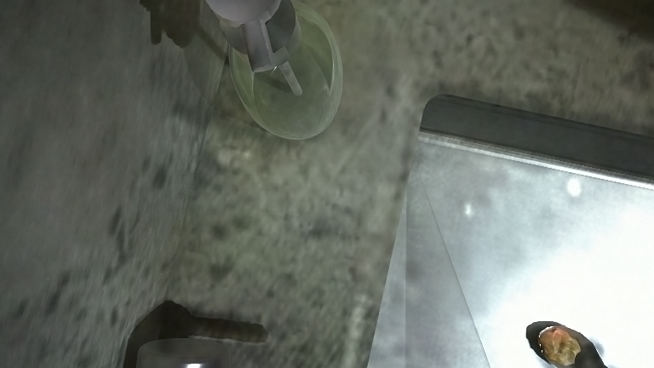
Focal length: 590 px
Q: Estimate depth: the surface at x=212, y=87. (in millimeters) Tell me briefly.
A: Looks like 351 millimeters.
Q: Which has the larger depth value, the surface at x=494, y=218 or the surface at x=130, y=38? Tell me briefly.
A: the surface at x=494, y=218
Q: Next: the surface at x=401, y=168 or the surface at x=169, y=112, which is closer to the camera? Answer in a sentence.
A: I'd say the surface at x=169, y=112.
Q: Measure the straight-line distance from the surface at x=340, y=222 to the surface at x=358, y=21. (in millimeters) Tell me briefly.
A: Approximately 124 millimeters.
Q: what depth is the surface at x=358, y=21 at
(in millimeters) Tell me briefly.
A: 362 millimeters, roughly.
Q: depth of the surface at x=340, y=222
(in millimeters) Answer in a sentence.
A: Its depth is about 357 millimeters.
